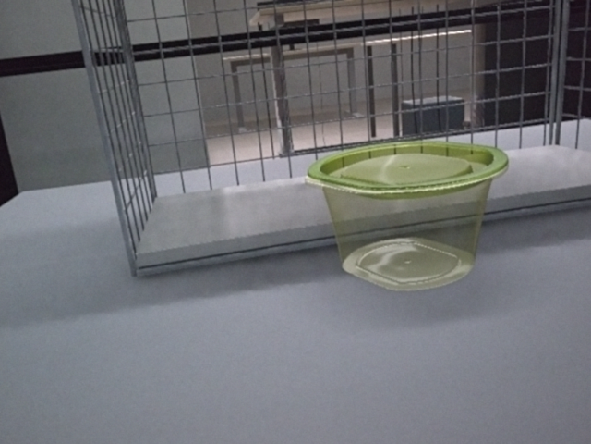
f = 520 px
(1) Report the depth value at the point at (x=582, y=162). In inches, please. Leave out the unit.
Solution: 16.9
(2) From the camera's viewpoint, is the round clear container near (x=401, y=252) closer in than the point at (x=163, y=208)? Answer yes or no.
Solution: Yes
(3) So how far away from us is the point at (x=253, y=204) in this picture (inches)? Leave out the unit.
Solution: 15.8
(4) quick q: the point at (x=255, y=213) farther from cam than the point at (x=354, y=34)? Answer yes or no.
Solution: No
(5) Range to the point at (x=195, y=227) (inches)? Leave out the unit.
Solution: 14.3
(6) Please verify whether the lens is less than 10 inches from the point at (x=176, y=199). Answer yes or no.
Solution: No
(7) Not the pixel distance, the real one: how far is the point at (x=195, y=227) from the round clear container near (x=401, y=252) (inches)? Leave out the unit.
Solution: 6.2
(8) How far do you reckon the point at (x=582, y=162) is from the point at (x=176, y=199) (inches)? Leave out the unit.
Solution: 13.2
